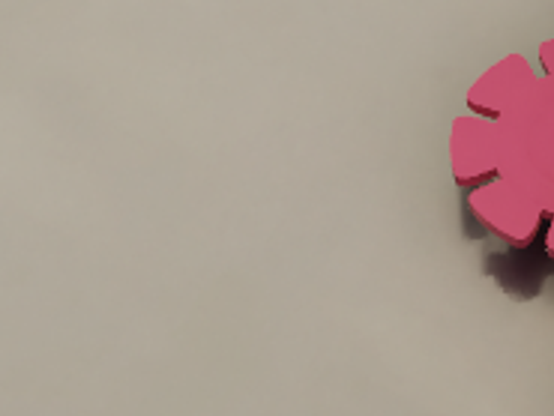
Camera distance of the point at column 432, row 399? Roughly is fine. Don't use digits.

Forty centimetres.

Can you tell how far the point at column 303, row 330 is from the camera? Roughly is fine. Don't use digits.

Forty centimetres.

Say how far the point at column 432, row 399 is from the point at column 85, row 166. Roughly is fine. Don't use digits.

Six centimetres.

